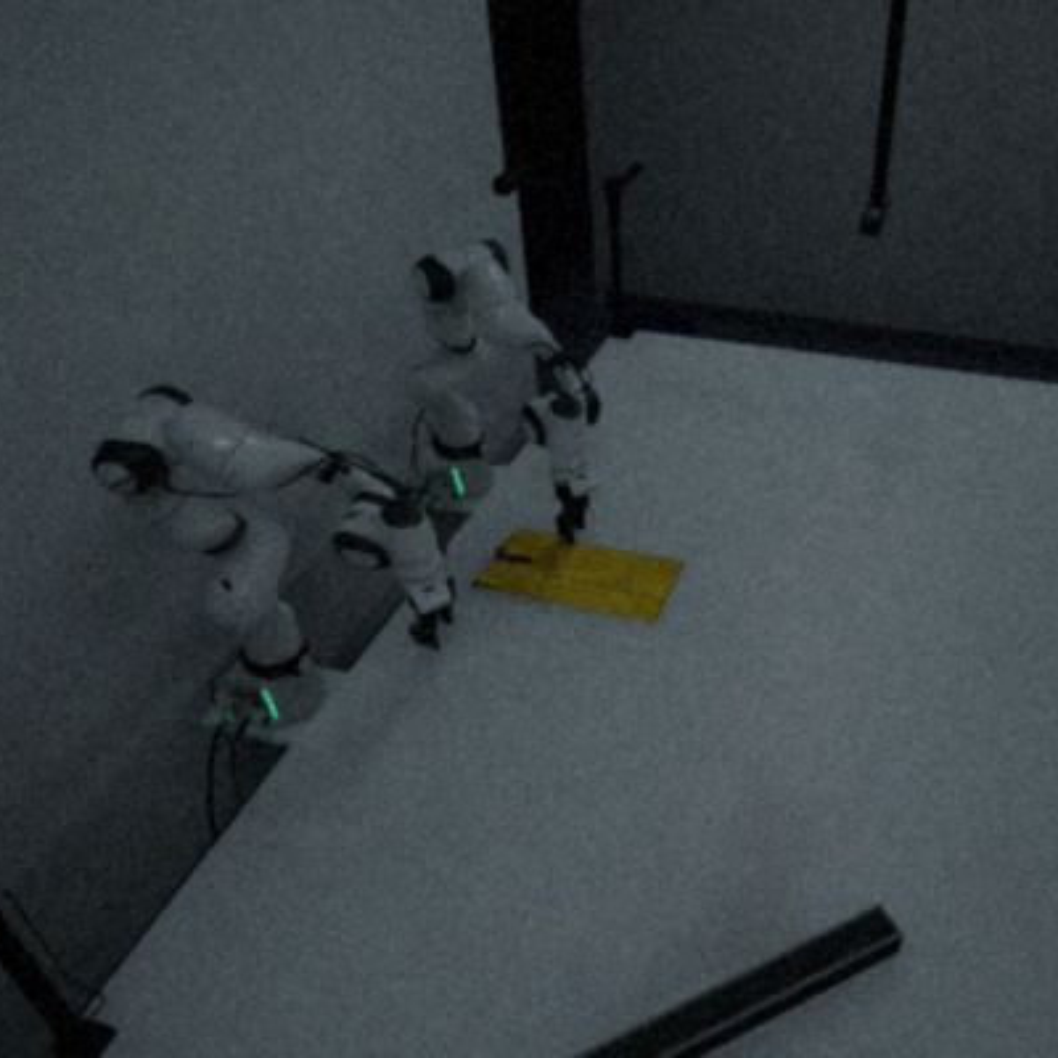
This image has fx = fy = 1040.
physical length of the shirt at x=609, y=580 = 0.41 metres.
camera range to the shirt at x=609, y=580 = 2.30 metres.
